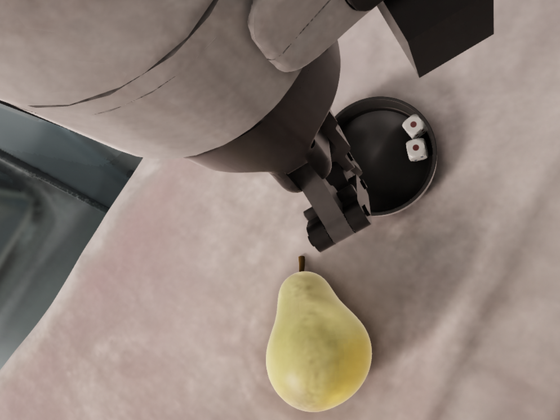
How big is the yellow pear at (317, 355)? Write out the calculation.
Actual size ~ 7.3 cm
Edge pixels: (277, 308), (351, 396)
Size in the image = sqrt((351 - 277)**2 + (396 - 308)**2) = 115 px
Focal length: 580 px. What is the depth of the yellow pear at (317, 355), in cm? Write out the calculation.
Depth = focal length * actual size / size in the image = 580 * 7.3 / 115 = 36.8 cm
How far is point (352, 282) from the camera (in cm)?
40.1
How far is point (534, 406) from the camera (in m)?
0.356
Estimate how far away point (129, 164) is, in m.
0.884
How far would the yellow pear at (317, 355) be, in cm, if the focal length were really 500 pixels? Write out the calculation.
Depth = focal length * actual size / size in the image = 500 * 7.3 / 115 = 31.7 cm
